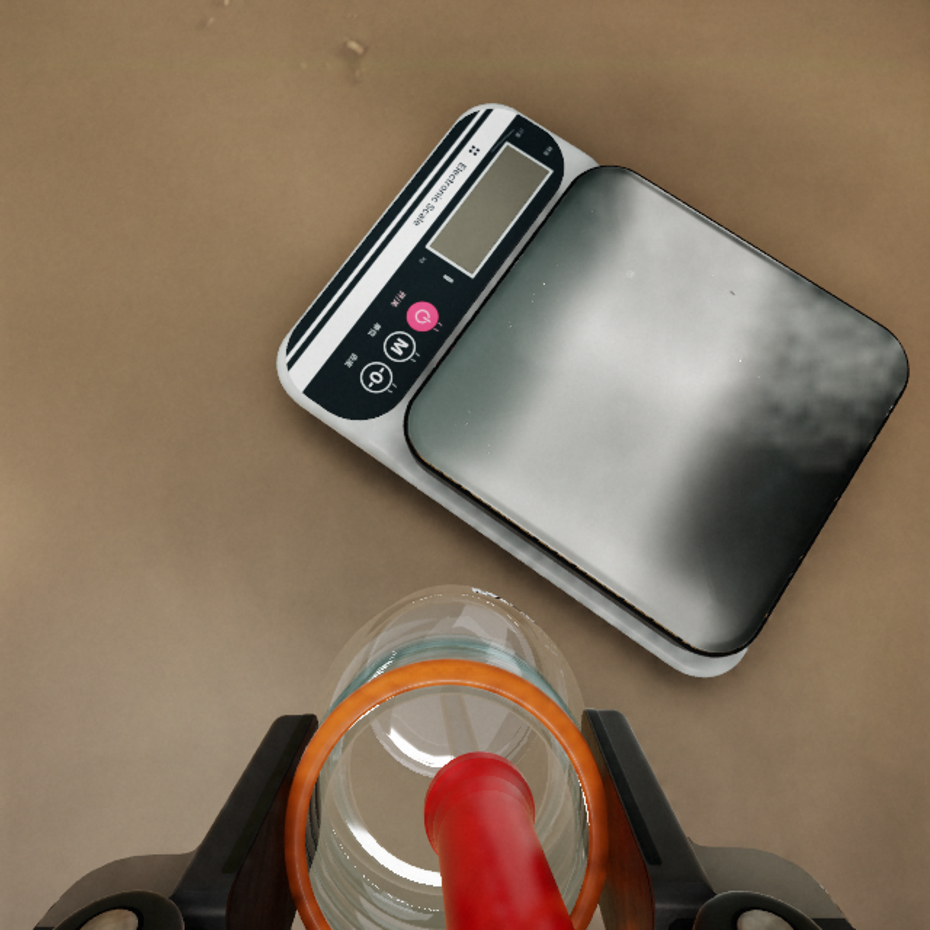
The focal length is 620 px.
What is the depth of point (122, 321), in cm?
25.1
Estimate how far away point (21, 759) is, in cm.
22.3
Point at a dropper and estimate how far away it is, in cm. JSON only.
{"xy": [472, 821], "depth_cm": 8.0}
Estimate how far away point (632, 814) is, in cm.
7.0
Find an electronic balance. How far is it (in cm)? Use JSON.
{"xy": [734, 406], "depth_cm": 21.4}
